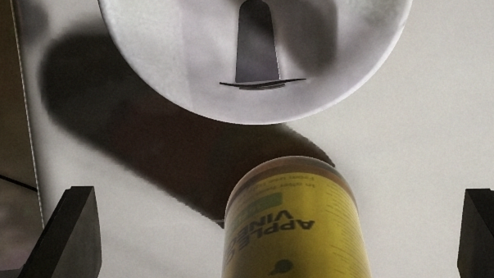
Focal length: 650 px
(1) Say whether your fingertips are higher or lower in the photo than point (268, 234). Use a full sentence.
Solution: In the photo, the fingertips appear higher than point (268, 234).
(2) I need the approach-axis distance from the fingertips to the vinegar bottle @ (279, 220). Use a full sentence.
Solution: The vinegar bottle @ (279, 220) lies ahead of the gripper tips, along the gripper axis, by 10.4 centimeters.
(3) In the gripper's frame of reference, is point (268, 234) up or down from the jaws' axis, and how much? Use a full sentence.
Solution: The TCP, moving up or down in gripper coordinates to center on point (268, 234), needs to go 8.3 centimeters down.
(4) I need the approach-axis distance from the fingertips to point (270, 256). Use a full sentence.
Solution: Point (270, 256) lies ahead of the gripper tips, along the gripper axis, by 8.1 centimeters.
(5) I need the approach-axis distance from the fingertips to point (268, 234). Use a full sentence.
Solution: Point (268, 234) lies ahead of the gripper tips, along the gripper axis, by 9.6 centimeters.
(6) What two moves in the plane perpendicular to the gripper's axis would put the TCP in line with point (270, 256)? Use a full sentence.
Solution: The alignment correction needed for point (270, 256) in the gripper's frame is 0.1 centimeters right and 8.3 centimeters down.
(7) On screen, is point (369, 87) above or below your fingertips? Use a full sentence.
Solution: Point (369, 87) appears above the fingertips in the image.
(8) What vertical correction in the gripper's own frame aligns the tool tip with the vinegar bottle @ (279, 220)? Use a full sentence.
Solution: The up/down offset of the vinegar bottle @ (279, 220) from the tool axis, in gripper coordinates, is 8.1 centimeters down.
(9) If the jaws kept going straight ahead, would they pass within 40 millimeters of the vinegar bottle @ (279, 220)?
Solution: no
